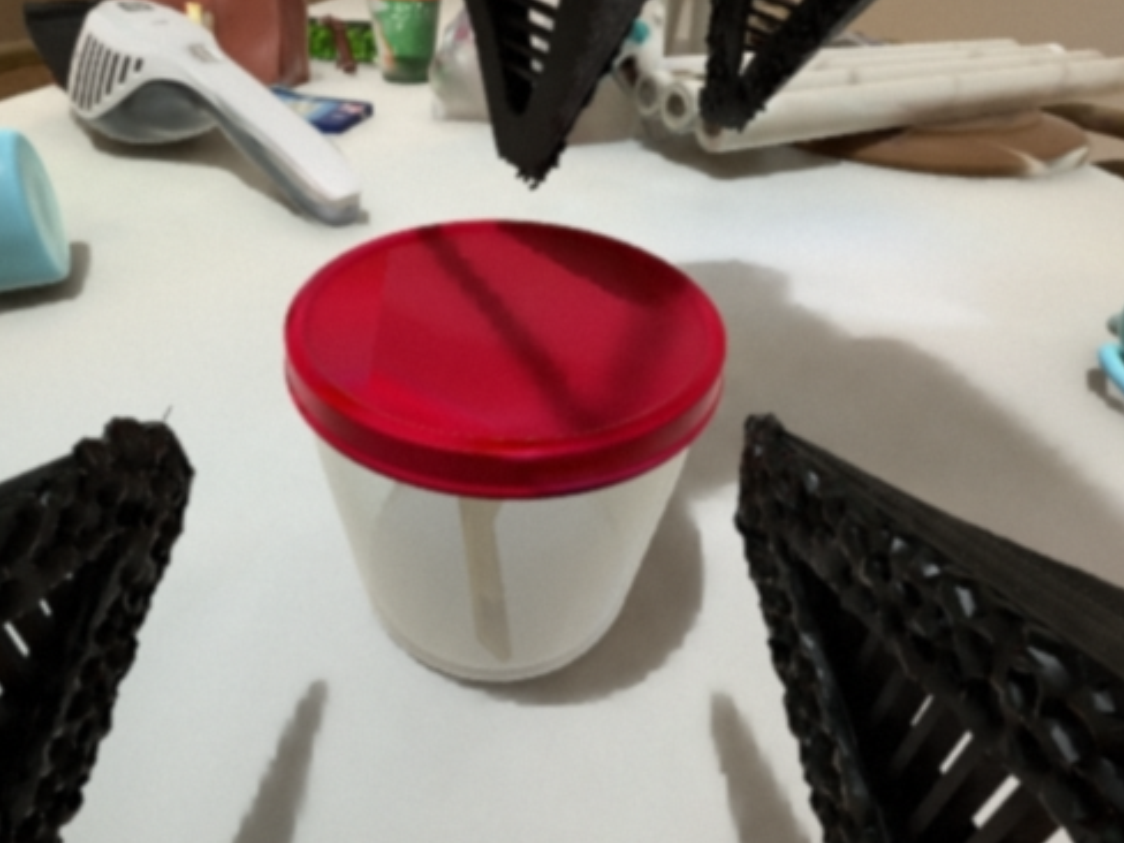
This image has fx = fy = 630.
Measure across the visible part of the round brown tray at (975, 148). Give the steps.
Real size ≈ 23.5 cm
Edge pixels: (831, 158), (1089, 137)
Size in the image = √((1089 − 831)² + (158 − 137)²) = 259 px
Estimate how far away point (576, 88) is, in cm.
13.5
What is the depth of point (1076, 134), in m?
0.556
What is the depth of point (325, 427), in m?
0.116
